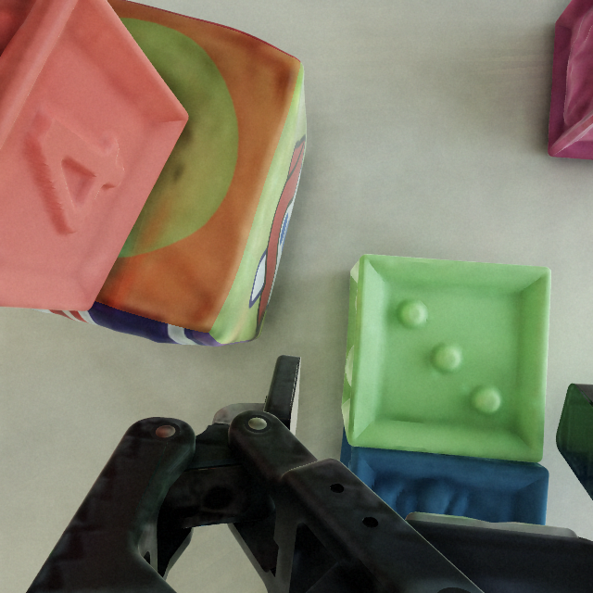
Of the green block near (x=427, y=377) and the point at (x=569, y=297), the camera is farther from the point at (x=569, y=297).
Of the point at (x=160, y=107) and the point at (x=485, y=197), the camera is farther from the point at (x=485, y=197).
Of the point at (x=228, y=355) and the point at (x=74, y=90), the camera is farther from the point at (x=228, y=355).
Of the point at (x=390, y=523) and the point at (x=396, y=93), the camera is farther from the point at (x=396, y=93).
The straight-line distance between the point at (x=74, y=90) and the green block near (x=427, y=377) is 11.3cm.
